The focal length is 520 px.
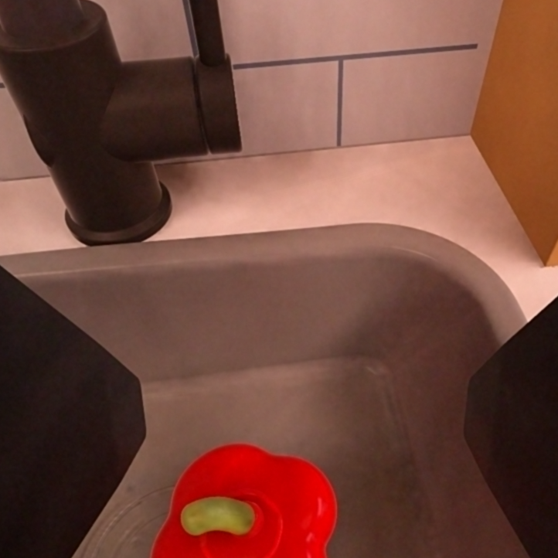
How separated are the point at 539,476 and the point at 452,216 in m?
0.13

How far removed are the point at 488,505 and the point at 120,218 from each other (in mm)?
144

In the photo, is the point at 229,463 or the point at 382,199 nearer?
the point at 229,463

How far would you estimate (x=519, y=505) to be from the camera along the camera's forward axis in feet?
0.22

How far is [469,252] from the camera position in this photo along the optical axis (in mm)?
165

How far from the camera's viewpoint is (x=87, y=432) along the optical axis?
7.2 cm

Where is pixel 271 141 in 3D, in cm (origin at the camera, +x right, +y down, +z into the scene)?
(-0.2, -5.3, 21.0)

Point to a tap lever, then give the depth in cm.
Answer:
[221,101], 15.4 cm

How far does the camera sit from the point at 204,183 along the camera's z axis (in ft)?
0.67

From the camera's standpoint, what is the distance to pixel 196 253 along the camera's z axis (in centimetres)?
17.2

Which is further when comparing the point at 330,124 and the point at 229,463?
the point at 330,124

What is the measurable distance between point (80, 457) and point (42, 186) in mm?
164

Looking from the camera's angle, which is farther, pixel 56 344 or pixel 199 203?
pixel 199 203

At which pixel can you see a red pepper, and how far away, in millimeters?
(263, 543), 121 millimeters

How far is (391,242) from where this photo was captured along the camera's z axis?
0.558 ft

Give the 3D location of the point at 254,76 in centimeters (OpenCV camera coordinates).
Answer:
(-0.8, -7.1, 19.0)

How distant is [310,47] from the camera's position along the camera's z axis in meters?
0.18

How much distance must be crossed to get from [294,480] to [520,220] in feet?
0.39

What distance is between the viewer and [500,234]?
0.18 m
